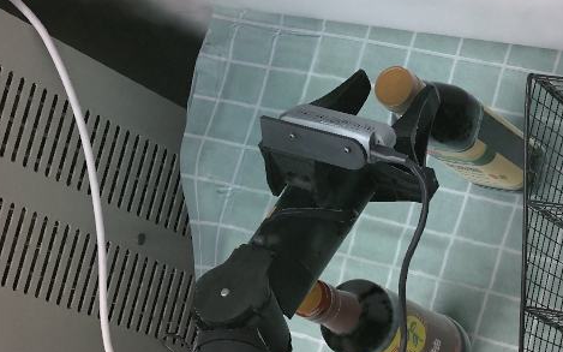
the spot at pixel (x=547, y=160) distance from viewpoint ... 162 centimetres
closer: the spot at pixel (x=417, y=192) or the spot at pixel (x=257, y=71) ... The spot at pixel (x=417, y=192)
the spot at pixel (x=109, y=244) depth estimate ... 181 centimetres
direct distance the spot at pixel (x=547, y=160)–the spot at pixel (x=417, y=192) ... 29 centimetres
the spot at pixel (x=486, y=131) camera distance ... 150 centimetres
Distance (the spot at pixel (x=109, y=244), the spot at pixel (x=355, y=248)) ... 26 centimetres
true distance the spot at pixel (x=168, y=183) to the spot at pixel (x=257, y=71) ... 17 centimetres
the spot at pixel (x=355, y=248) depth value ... 168 centimetres
